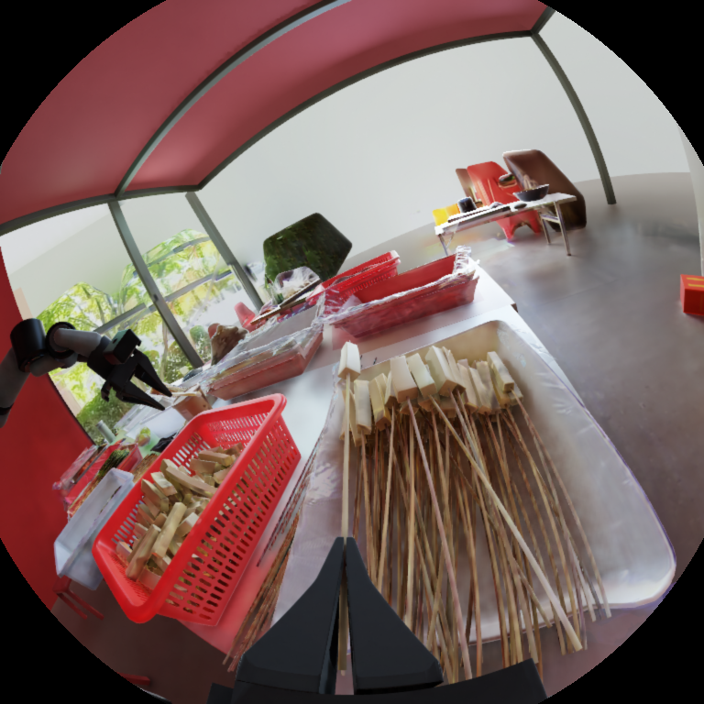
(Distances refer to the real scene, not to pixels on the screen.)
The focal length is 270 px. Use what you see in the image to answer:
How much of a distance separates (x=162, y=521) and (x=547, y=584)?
395mm

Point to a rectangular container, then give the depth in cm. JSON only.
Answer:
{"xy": [294, 338], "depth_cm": 64.0}

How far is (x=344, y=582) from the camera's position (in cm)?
8.3

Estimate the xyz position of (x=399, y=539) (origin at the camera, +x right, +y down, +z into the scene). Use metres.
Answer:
(0.036, 0.142, 0.172)

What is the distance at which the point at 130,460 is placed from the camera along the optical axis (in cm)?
63.7

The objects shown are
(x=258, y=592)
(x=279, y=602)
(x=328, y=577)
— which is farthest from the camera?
(x=258, y=592)

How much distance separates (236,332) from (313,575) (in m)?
1.050

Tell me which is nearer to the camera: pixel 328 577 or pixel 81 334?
pixel 328 577

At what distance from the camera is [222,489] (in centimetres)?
23.6

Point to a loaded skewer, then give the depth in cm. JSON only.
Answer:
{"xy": [365, 420], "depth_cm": 28.9}

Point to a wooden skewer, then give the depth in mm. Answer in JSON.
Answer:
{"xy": [343, 632], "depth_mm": 62}

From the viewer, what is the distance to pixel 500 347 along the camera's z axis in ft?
1.128

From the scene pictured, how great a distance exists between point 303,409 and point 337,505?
29.9 centimetres

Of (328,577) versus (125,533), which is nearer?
(328,577)

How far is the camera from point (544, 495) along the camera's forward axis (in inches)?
5.87

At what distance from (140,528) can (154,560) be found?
76 millimetres

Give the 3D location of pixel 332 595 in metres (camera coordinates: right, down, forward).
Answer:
(-0.006, 0.075, 0.061)

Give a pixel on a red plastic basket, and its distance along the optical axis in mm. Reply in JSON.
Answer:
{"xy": [269, 403], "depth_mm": 383}

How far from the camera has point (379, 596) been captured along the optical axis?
0.060 metres

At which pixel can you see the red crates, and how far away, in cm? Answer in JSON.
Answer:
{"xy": [449, 276], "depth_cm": 56.7}

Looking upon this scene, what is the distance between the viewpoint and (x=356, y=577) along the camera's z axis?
0.232 ft

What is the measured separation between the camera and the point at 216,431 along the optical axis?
0.466 meters
